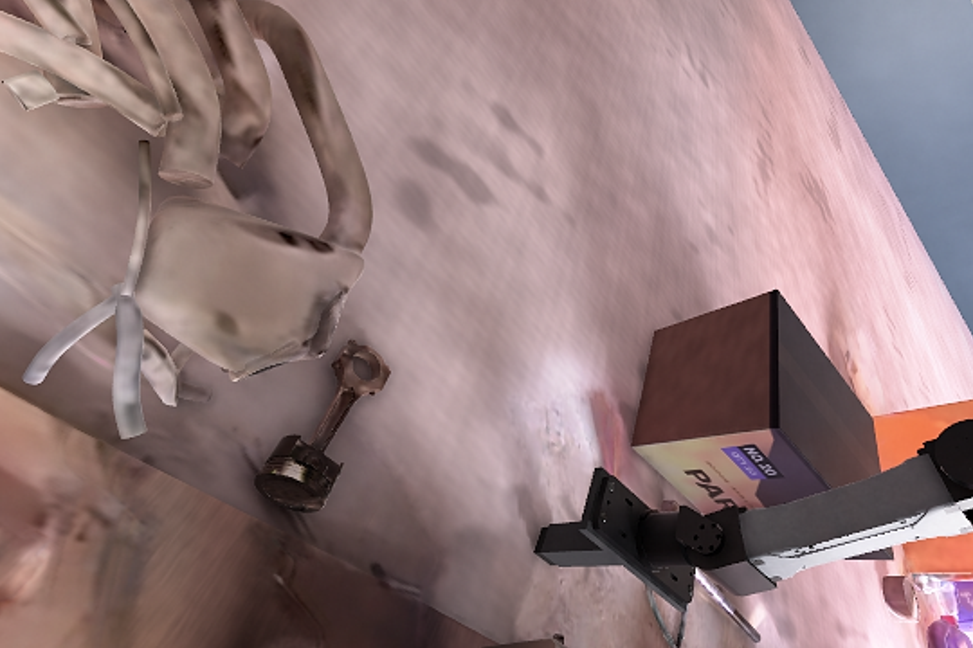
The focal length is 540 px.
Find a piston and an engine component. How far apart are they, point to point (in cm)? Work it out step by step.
Piston: at (307, 477), depth ≈ 52.0 cm
Engine component: at (256, 308), depth ≈ 44.4 cm
Difference in the image plane ≈ 16.5 cm
Depth difference = 52.0 - 44.4 = 7.6 cm
Total distance = √(difference in the image plane² + depth difference²) = √(16.5² + 7.6²) = 18.2 cm
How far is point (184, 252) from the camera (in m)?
0.422
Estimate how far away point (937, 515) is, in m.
0.479
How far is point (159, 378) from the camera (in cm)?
46.1
